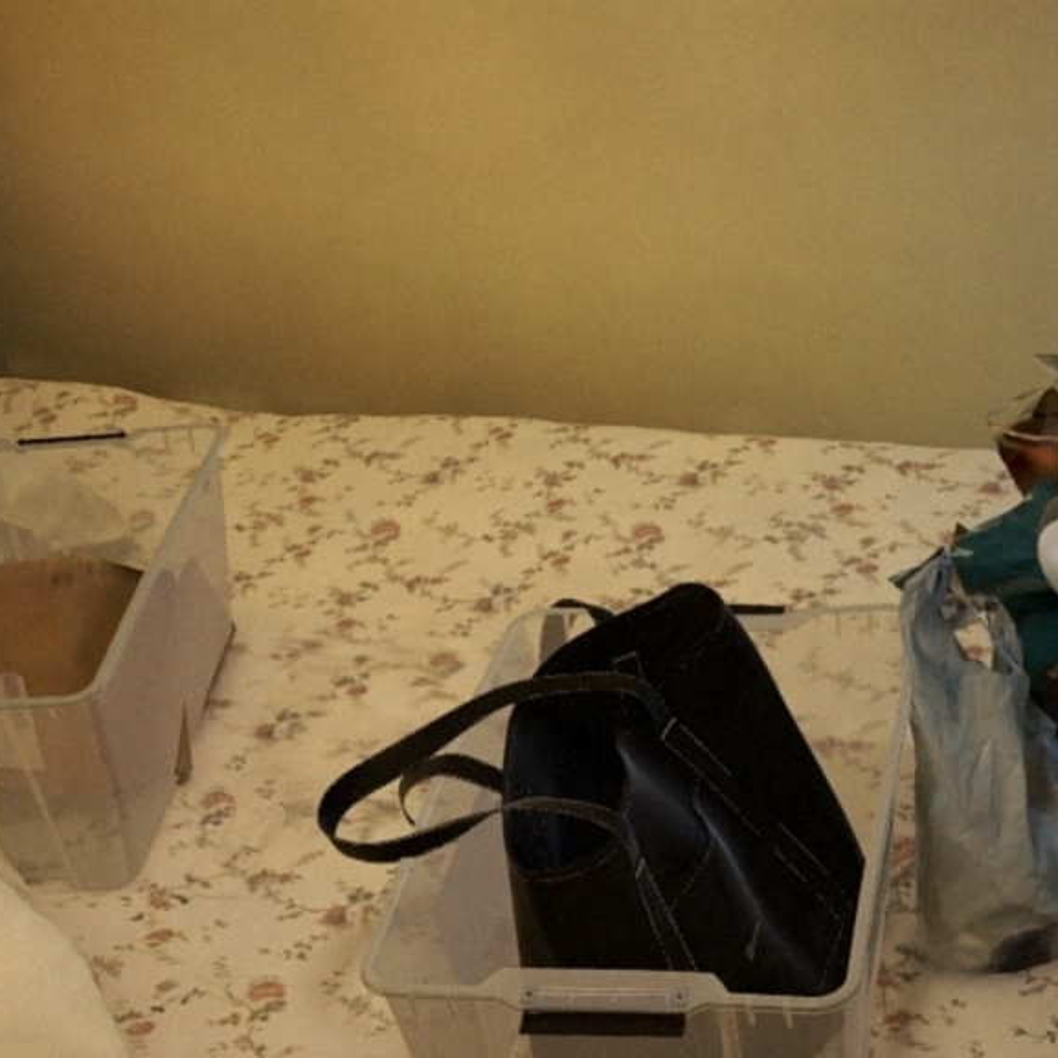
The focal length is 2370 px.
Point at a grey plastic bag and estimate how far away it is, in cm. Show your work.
Location: (992, 834)
Edges: (1009, 615), (1029, 969)
Size in the image = √((1029 − 1009)² + (969 − 615)²) = 355 px
True size ≈ 32.6 cm
Depth = focal length × true size / size in the image = 2370 × 32.6 / 355 = 217.6 cm
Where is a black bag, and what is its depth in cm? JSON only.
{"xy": [717, 825], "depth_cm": 202.9}
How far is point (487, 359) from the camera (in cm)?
340.2
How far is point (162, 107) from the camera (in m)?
3.406
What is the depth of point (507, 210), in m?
3.253
